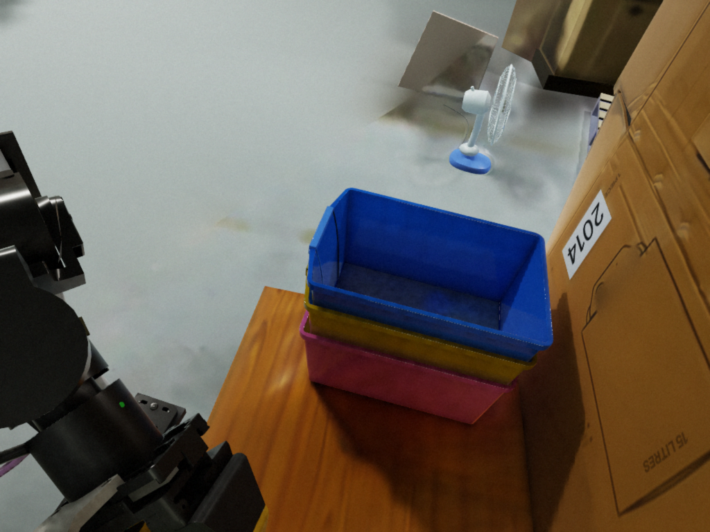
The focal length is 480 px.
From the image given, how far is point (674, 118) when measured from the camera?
567 millimetres

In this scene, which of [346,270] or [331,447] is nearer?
[331,447]

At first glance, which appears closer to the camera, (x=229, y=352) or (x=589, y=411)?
(x=589, y=411)

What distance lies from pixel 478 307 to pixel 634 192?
0.962ft

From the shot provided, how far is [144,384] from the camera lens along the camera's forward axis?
5.706 ft

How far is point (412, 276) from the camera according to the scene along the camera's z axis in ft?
2.728

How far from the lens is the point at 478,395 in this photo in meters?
0.703

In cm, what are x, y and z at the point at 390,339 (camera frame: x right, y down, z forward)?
(4.8, 10.0, 65.7)

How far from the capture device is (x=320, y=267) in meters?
0.671

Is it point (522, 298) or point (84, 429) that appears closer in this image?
point (84, 429)

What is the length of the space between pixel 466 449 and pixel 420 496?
109mm

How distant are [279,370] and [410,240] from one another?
0.308m

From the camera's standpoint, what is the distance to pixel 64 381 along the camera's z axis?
19.9cm

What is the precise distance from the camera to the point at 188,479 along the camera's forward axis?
0.273 meters

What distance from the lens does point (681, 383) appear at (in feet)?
1.463

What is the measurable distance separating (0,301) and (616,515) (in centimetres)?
56.5

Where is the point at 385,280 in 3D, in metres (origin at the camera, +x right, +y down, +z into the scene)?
(0.053, 0.025, 0.824)

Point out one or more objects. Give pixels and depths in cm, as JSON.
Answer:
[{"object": "pink plastic bin", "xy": [433, 386], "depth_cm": 71.4}, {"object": "blue plastic bin", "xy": [379, 258], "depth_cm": 82.4}, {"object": "yellow plastic bin", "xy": [461, 353], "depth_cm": 64.0}]
